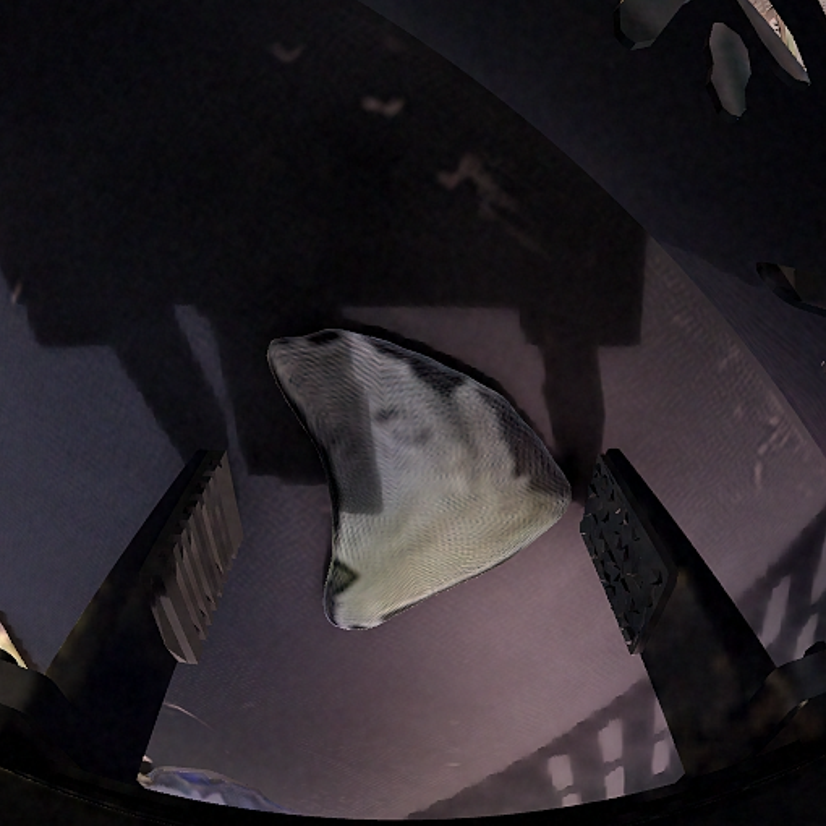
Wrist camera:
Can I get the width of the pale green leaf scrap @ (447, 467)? 1.8 inches or so.
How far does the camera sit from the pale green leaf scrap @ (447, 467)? The pale green leaf scrap @ (447, 467) sits about 4.2 inches away.
